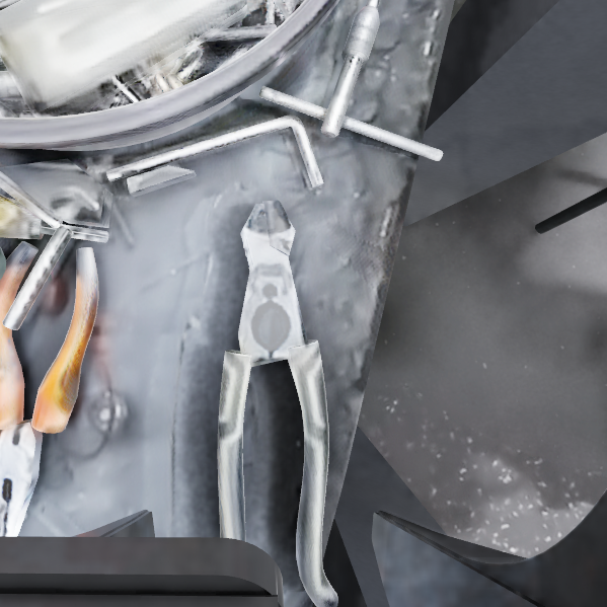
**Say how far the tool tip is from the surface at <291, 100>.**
7.2 inches

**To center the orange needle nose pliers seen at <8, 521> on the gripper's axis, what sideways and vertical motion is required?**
4.6 inches left, then 2.7 inches down

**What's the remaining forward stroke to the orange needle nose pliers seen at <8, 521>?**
2.1 inches

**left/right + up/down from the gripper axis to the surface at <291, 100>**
0.6 inches right, then 4.6 inches up

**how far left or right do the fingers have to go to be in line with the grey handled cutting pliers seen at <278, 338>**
0.3 inches right

